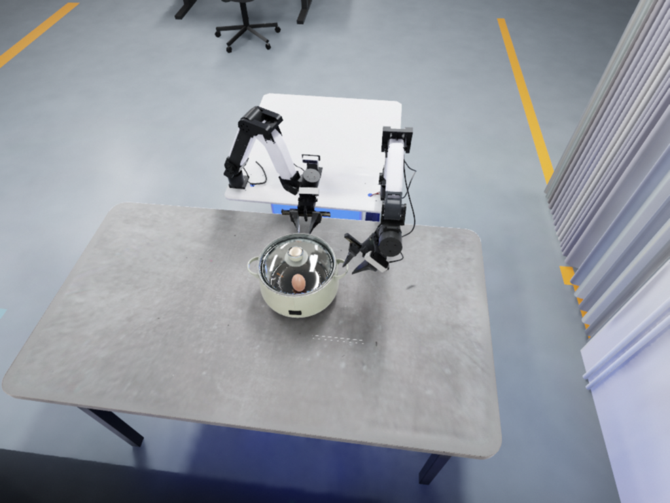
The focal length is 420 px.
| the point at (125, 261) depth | 5 ft |
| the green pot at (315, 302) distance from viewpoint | 4 ft |
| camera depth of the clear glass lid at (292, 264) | 4 ft |
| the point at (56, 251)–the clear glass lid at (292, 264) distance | 6 ft |
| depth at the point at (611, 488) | 5 ft |
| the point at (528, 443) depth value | 6 ft |
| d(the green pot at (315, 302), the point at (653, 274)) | 4 ft |
